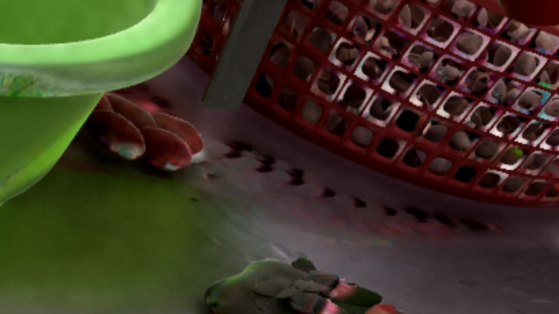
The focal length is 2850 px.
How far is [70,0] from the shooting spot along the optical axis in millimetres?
1385

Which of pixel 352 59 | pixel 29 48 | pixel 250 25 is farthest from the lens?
pixel 352 59

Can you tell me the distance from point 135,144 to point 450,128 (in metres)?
0.180

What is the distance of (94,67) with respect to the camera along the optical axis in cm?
117.6

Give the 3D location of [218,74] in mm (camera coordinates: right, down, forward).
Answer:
(-30, -40, 1377)

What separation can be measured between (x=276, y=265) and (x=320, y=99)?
0.605ft

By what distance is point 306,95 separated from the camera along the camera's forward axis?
150.3 centimetres

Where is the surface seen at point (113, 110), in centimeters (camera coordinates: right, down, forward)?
(-8.4, -2.3, 143.8)

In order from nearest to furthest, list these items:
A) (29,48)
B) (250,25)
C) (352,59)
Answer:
(29,48) < (250,25) < (352,59)

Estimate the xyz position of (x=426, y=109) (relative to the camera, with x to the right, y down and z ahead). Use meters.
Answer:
(0.076, -0.025, 1.486)

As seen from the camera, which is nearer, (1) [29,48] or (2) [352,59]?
(1) [29,48]

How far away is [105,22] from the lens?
135.2cm

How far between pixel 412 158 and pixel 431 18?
0.094 meters

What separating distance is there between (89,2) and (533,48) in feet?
0.792

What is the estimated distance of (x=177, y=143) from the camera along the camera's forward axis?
4.669 ft

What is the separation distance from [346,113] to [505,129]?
9.6 cm

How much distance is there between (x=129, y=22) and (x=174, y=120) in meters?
0.133

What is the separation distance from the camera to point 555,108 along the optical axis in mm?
1517

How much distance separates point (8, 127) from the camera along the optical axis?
119.9cm

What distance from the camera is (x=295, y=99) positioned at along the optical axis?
5.032 ft

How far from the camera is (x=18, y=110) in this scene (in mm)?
1194
